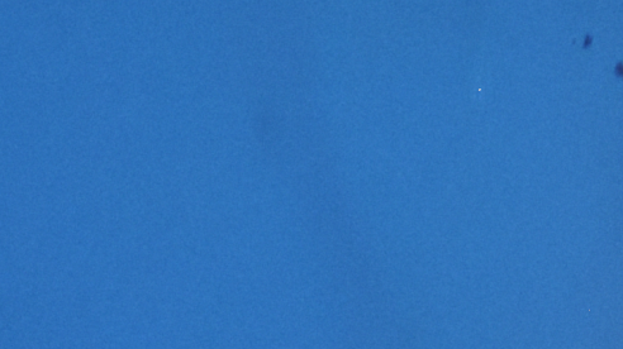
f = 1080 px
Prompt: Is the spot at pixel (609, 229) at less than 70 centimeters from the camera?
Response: Yep

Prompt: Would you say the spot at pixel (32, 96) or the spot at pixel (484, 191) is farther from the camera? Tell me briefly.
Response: The spot at pixel (484, 191) lies farther out.

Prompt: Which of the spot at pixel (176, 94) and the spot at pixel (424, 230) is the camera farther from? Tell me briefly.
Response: The spot at pixel (424, 230).

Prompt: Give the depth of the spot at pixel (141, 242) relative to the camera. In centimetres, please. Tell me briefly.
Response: Approximately 20.7 centimeters.

